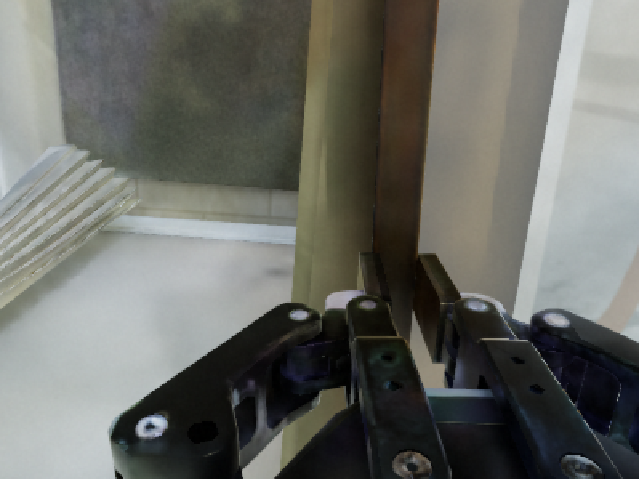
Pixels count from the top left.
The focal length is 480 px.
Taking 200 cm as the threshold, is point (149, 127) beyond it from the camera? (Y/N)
N

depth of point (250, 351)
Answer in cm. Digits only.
10.6

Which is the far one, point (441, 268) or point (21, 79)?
point (21, 79)

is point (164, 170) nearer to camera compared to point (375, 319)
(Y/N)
N

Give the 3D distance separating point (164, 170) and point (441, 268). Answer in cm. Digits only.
99.3

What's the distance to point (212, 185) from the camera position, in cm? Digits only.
107.7

